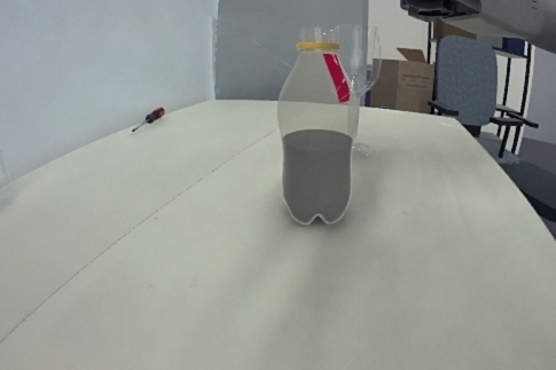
Width of the bottle please. Measure in cm. Tell me briefly.
Answer:
5.6 centimeters wide.
the depth at the clear drinking glass located at 13,194? Measure in cm. Tell me briefly.
Answer:
Maybe 20.7 centimeters.
What's the depth to the bottle? Measure in cm. Tell me briefly.
Answer:
Looks like 16.6 centimeters.
